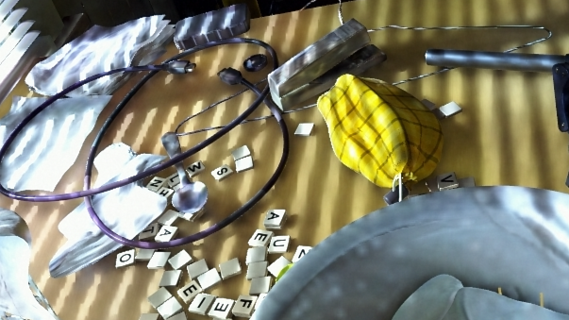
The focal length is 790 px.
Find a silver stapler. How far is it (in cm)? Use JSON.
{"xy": [303, 78], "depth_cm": 90.4}
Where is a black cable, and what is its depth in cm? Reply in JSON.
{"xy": [183, 66], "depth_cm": 102.2}
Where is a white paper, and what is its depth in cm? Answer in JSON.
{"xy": [52, 80], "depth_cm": 109.0}
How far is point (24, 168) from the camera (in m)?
0.93
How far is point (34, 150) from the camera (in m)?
0.96
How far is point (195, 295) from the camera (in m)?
0.71
